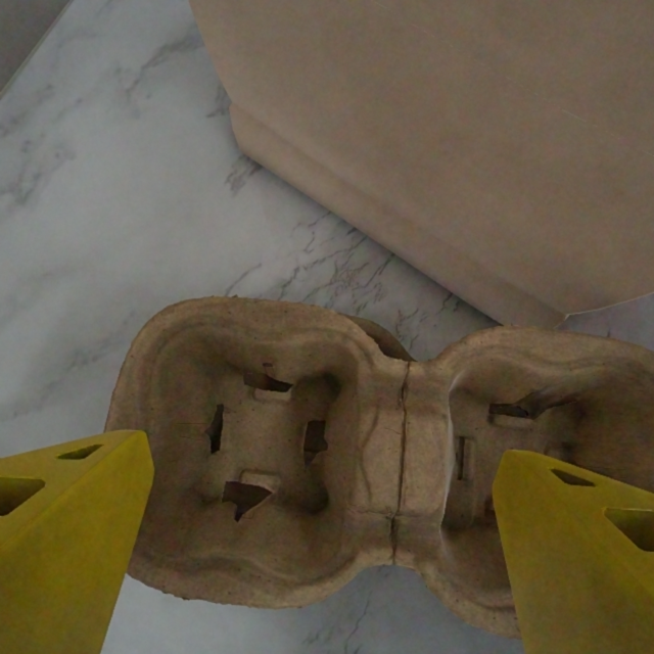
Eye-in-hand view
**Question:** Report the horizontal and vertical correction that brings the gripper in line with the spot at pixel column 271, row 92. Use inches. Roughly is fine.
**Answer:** left 1 inch, up 2 inches

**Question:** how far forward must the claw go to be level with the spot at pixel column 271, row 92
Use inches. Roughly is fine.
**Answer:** approx. 6 inches

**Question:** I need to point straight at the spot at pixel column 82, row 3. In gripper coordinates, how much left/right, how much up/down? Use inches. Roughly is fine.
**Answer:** left 7 inches, up 4 inches

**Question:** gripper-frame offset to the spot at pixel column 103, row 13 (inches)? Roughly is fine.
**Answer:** left 6 inches, up 4 inches, forward 12 inches

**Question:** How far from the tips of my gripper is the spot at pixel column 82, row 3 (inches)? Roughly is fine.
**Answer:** approx. 14 inches

